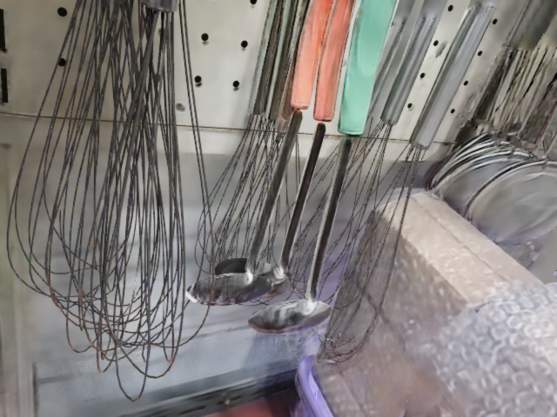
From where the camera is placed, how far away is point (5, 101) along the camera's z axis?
28.9cm

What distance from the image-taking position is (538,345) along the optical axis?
292 mm

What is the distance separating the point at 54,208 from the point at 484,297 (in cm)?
29.1

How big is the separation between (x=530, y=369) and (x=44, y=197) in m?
0.336

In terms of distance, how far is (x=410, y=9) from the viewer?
1.168ft

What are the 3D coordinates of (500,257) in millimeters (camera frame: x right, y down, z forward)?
(180, 40, 376)

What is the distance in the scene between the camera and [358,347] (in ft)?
1.356

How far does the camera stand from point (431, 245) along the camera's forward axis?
0.378 m

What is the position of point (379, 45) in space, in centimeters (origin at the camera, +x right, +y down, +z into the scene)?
(5.4, -8.7, 24.7)

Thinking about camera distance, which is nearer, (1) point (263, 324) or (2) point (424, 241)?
(1) point (263, 324)

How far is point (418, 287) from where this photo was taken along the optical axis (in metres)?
0.370

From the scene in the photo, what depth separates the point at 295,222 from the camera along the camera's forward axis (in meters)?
0.317

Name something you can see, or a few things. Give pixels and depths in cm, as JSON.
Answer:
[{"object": "hanging whisk", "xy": [480, 17], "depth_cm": 30.2}, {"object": "mint handled utensil", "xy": [358, 96], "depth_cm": 24.9}, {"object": "orange ladle", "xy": [337, 15], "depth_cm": 25.8}]

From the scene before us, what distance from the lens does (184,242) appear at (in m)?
0.195

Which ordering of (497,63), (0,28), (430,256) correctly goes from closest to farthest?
(0,28) < (430,256) < (497,63)

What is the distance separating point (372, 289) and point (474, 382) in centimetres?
12.9

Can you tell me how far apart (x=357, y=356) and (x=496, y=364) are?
0.503ft

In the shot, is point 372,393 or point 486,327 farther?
point 372,393
